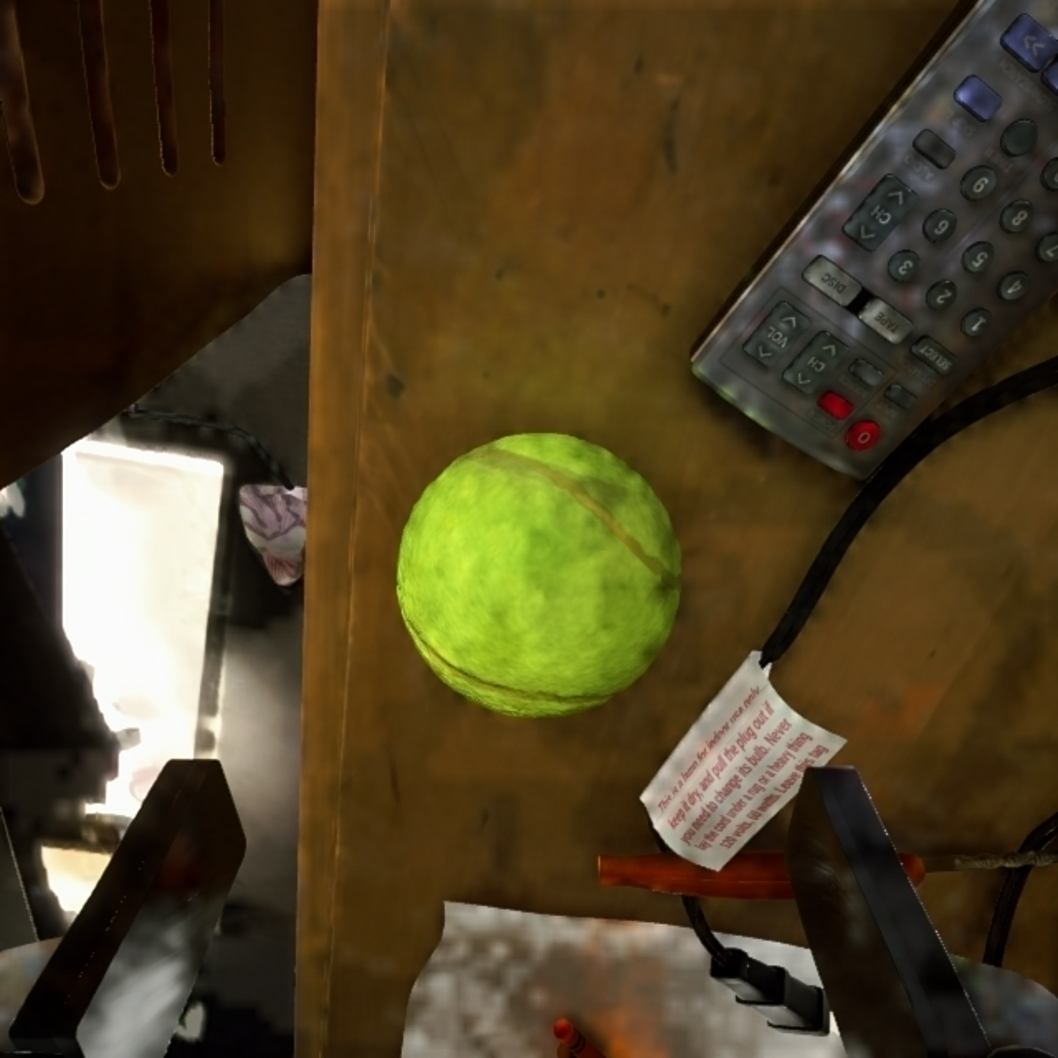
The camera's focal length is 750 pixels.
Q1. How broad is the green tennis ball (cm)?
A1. Best guess: 5.7 centimeters.

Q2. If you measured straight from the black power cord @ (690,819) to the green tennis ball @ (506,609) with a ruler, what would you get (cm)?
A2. Around 12.1 centimeters.

